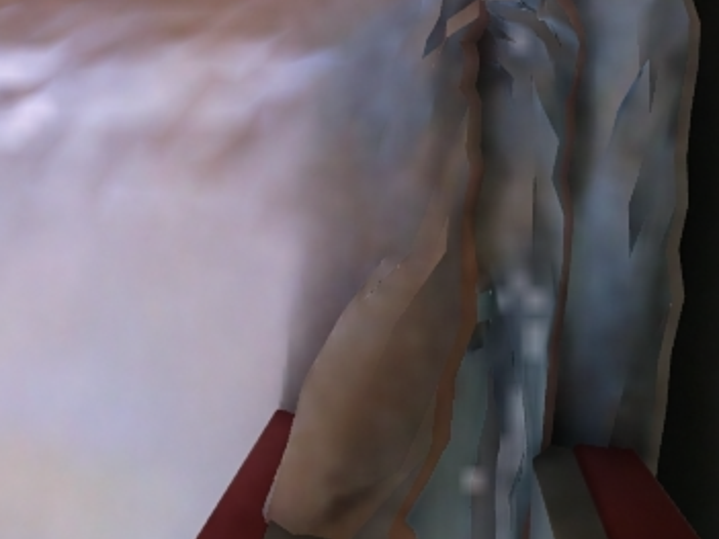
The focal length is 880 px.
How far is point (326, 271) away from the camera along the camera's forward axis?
6.5 cm

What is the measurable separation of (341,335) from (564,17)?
0.085ft

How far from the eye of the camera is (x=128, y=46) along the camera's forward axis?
0.08 m

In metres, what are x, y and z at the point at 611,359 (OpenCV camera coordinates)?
(0.018, 0.006, 0.060)

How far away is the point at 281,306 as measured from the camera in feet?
0.23

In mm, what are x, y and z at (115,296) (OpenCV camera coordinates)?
(-23, 3, 88)

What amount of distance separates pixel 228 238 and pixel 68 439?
0.04 meters

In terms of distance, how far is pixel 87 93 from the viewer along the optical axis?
85 mm

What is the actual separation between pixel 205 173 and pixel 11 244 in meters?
0.03

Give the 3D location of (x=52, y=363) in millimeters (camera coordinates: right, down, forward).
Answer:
(-32, 10, 96)

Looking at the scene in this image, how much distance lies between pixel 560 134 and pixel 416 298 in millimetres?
15

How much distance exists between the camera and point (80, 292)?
91 millimetres

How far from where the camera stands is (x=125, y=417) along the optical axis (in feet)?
0.30

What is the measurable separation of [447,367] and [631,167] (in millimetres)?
19

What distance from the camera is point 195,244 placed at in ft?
0.26

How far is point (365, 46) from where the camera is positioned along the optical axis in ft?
0.21

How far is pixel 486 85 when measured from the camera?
6.2cm
